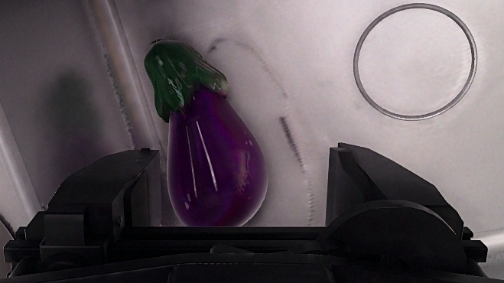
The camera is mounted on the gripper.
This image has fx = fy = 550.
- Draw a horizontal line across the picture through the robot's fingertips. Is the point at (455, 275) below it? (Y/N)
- Y
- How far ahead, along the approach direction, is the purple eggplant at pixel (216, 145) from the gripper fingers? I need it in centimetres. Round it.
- 4 centimetres
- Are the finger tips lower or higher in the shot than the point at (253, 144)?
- lower
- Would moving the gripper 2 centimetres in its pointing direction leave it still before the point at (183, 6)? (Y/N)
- Y
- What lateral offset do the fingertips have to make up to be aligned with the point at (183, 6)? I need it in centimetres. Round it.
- left 2 centimetres
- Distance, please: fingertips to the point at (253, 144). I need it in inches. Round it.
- 2 inches
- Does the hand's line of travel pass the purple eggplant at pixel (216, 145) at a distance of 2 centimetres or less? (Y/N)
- Y
